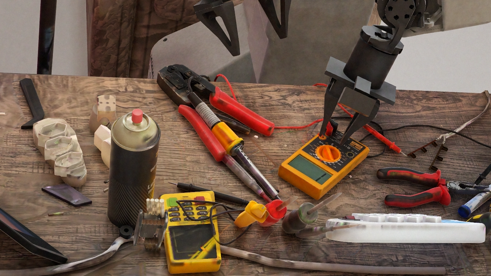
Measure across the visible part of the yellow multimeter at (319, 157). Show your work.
True size ≈ 7.3 cm
Endpoints: (306, 143), (340, 180)
Size in the image = √((340 - 306)² + (180 - 143)²) = 50 px
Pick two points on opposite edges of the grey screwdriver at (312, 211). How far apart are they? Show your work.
True size ≈ 2.3 cm
Endpoints: (306, 202), (317, 218)
Size in the image = √((317 - 306)² + (218 - 202)²) = 19 px
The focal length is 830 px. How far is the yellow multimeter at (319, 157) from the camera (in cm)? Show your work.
Depth = focal length × true size / size in the image = 830 × 7.3 / 50 = 121.2 cm
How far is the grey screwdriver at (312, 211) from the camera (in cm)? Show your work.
Depth = focal length × true size / size in the image = 830 × 2.3 / 19 = 100.5 cm
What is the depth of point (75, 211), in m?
1.06
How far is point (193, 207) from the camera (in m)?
1.08
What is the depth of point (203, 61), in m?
1.82
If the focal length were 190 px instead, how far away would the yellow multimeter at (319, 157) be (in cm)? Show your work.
Depth = focal length × true size / size in the image = 190 × 7.3 / 50 = 27.7 cm
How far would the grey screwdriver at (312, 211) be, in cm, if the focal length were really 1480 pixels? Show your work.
Depth = focal length × true size / size in the image = 1480 × 2.3 / 19 = 179.2 cm
